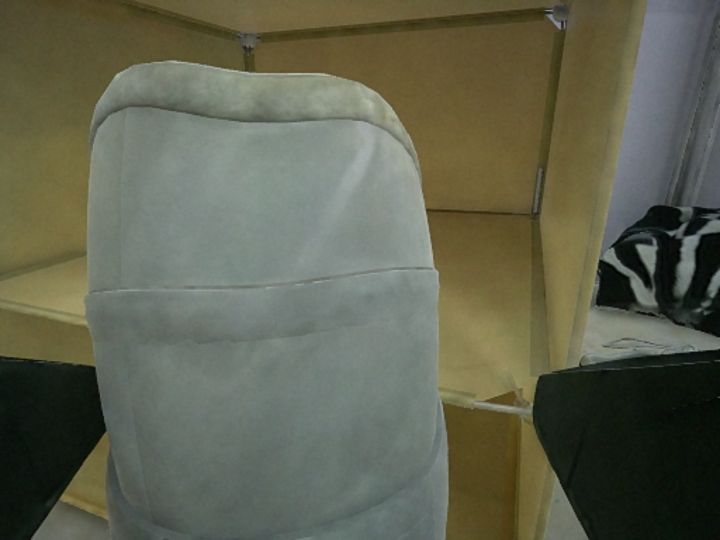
What's the sideways correction so the jaws line up with pixel (481, 333) (inches)? right by 2.7 inches
How far ahead of your fingertips is pixel (539, 163), counting only the way the gripper faces (inches)? 14.9 inches
Should the arm shift up or down, in the image from its camera, to be aimed at pixel (478, 491)? down
How far forward must the end effector still travel before its fingertips draw even with pixel (481, 333) (inches)? 4.3 inches
